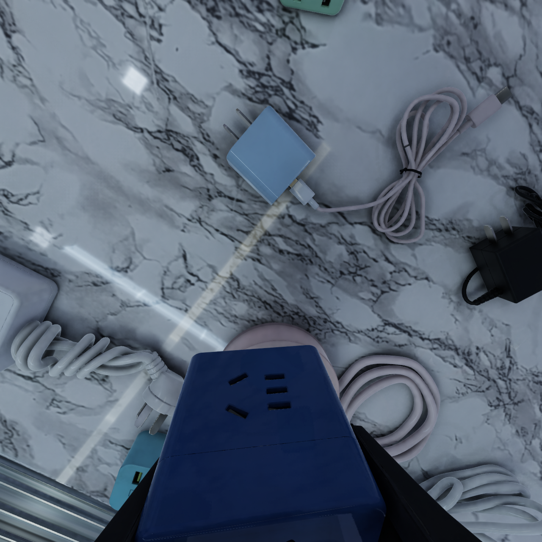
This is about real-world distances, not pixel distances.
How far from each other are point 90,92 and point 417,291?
0.289 metres

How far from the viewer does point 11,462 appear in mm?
212

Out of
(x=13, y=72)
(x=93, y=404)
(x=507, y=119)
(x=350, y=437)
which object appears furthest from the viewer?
(x=93, y=404)

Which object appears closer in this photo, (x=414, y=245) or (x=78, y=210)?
(x=78, y=210)

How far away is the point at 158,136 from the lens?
16.1 cm

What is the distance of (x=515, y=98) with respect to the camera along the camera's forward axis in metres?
0.173

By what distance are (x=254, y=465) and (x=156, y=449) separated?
0.193 metres

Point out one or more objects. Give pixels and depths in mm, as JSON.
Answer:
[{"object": "usb plug", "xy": [299, 193], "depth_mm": 160}, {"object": "black power adapter", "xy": [514, 258], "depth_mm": 170}, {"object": "light blue plug adapter", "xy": [260, 158], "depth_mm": 144}, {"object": "pink round power strip", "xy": [276, 330], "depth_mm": 182}, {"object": "white power strip", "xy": [22, 309], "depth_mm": 153}]

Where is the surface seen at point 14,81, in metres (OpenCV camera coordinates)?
(-0.168, -0.124, 0.149)

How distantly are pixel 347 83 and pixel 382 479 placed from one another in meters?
0.217

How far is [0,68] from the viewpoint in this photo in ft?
0.483

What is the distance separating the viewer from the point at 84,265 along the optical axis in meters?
0.176

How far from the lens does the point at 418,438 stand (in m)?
0.216

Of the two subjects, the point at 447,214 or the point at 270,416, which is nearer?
the point at 270,416

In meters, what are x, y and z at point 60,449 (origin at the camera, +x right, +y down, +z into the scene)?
(-0.191, 0.162, 0.207)

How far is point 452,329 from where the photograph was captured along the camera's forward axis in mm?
210

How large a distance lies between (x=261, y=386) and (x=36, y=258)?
0.661 feet

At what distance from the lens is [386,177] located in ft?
0.584
